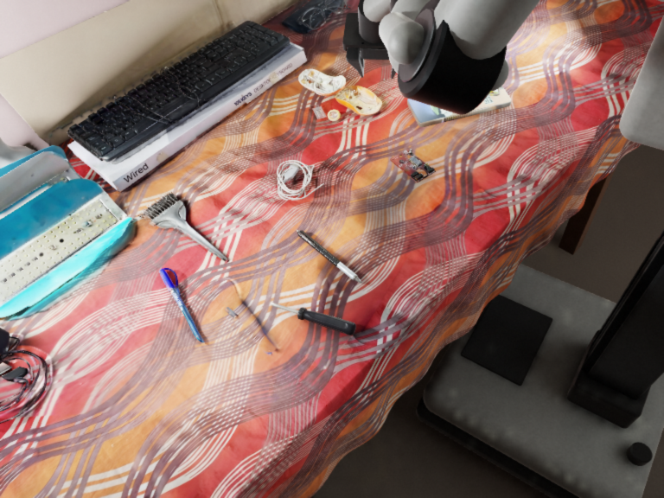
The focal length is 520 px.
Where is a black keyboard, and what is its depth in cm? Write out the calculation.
Pixel: (215, 65)
Edges: (84, 147), (272, 30)
Apparent size = sqrt((272 - 84)^2 + (147 - 30)^2) = 221 px
True size ≈ 44.7 cm
Distance from the camera = focal length * true size / apparent size = 520 * 44.7 / 221 = 105.2 cm
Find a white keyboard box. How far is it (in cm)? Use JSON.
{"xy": [118, 171], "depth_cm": 89.0}
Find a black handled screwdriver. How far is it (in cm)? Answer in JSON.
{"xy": [331, 323], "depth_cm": 67.6}
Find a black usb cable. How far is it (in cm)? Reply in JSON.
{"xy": [17, 373], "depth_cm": 69.5}
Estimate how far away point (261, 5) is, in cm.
116.3
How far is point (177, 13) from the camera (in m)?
1.05
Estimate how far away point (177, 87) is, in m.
0.99
